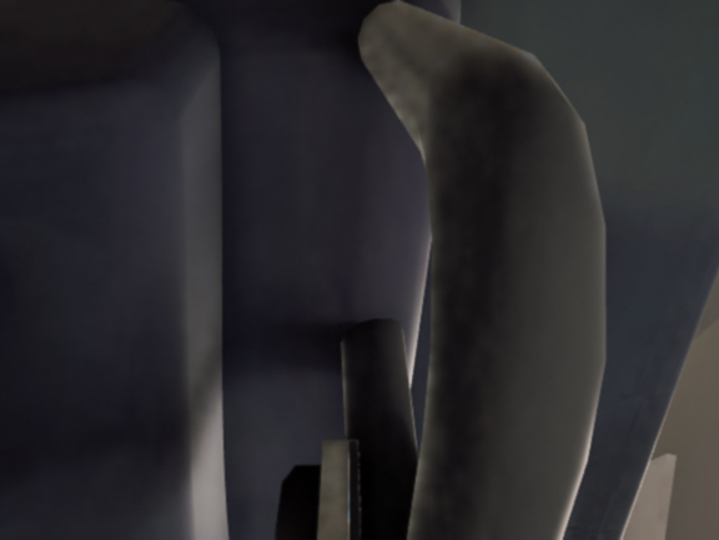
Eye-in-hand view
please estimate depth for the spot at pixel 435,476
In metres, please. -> 0.072 metres
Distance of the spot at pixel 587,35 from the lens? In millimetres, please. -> 187 millimetres
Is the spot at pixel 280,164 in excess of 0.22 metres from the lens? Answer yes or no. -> no
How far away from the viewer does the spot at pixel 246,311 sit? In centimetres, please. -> 19.2 centimetres
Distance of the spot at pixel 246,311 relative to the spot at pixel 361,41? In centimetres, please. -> 6.9 centimetres
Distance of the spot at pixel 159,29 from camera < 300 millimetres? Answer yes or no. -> yes
